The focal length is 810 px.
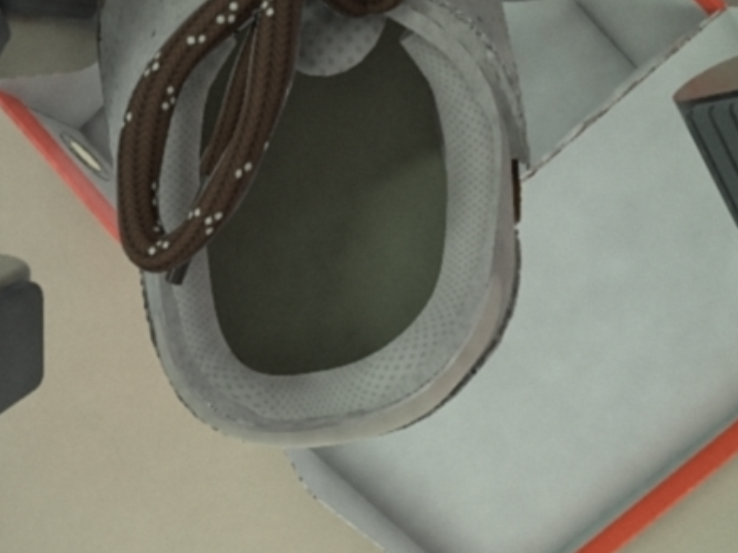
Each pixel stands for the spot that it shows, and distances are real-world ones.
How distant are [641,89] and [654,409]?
0.451 ft

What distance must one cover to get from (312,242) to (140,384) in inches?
9.75

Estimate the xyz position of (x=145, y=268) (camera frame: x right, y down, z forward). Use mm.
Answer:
(-25, -1, 90)

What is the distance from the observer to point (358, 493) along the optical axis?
31.8 centimetres

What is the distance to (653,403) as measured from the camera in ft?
1.134

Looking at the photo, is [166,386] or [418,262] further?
[166,386]

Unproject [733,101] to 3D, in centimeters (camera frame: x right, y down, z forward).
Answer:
(4.8, -2.3, 11.1)

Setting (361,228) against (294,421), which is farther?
(361,228)

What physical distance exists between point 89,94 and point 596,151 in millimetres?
215

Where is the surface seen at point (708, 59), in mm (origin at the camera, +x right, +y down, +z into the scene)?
(116, -74, 289)

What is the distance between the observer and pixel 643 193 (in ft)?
0.993

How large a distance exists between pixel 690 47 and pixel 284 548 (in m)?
0.268

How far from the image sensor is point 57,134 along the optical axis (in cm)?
33.2

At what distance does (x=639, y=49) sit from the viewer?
0.353 m

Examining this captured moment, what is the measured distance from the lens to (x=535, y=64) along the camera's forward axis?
0.367 m

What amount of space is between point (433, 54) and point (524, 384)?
0.763 ft

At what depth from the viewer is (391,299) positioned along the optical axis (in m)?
0.155

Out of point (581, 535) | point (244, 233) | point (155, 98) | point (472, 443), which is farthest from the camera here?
point (581, 535)

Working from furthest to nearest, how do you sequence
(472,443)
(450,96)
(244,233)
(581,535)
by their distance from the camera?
(581,535)
(472,443)
(244,233)
(450,96)

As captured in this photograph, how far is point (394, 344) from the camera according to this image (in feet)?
0.365

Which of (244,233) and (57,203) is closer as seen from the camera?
(244,233)

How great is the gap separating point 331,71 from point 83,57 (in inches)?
2.54

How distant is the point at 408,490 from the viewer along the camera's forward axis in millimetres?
326
